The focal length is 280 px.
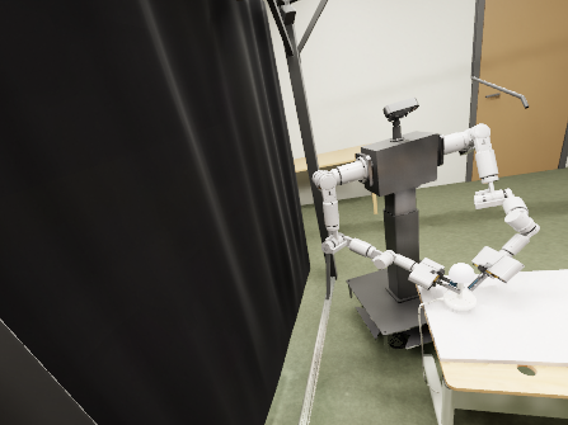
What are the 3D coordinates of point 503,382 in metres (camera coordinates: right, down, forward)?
(0.733, 0.573, 0.896)

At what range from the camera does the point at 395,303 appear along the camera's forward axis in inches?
67.25

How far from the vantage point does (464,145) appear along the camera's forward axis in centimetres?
149.1

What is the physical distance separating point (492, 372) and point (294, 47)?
195.2cm

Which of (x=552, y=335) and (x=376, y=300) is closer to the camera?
(x=552, y=335)

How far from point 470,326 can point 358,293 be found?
0.809 metres

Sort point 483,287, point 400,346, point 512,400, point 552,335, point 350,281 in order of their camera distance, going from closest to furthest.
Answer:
1. point 552,335
2. point 512,400
3. point 483,287
4. point 400,346
5. point 350,281

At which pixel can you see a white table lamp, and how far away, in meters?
(459,272), 1.127 meters

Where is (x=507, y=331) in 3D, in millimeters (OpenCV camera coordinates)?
(849, 462, 1046)

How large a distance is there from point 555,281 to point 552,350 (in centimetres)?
42.0

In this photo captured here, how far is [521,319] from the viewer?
1.086 meters

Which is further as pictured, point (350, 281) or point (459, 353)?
point (350, 281)

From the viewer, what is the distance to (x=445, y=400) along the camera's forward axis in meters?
1.141

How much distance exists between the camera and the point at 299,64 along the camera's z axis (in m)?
1.920

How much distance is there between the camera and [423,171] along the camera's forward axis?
4.743ft

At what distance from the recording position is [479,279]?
1.199 meters

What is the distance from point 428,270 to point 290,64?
151.2 centimetres

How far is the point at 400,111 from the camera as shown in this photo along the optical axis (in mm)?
1352
